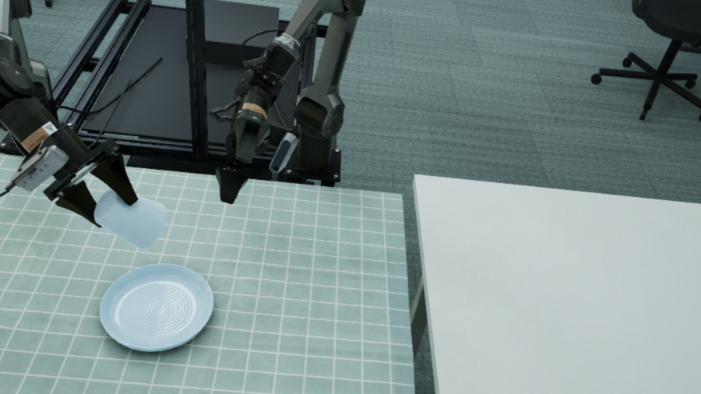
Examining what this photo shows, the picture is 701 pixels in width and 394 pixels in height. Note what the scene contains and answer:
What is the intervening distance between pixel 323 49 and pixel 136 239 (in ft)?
1.821

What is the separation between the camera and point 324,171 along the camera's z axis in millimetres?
1390

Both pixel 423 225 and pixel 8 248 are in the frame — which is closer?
pixel 8 248

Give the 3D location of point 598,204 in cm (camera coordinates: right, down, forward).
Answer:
(57.3, 1.7, 145.1)

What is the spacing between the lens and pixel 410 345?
1.086 m

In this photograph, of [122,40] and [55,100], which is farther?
[122,40]

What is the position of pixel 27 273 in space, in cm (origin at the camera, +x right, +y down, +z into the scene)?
(-56.0, 13.3, 109.6)

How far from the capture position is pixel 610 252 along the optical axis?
132.9cm

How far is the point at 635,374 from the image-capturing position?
3.594 ft

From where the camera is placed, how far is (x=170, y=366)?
0.997 m

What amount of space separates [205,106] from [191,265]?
386mm

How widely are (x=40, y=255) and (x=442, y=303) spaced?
2.405 feet

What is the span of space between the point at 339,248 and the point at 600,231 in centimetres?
58.6

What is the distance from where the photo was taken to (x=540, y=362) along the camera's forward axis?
1.090m

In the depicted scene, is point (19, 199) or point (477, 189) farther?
point (477, 189)

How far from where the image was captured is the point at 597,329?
3.816 ft

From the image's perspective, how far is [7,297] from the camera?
1056 millimetres
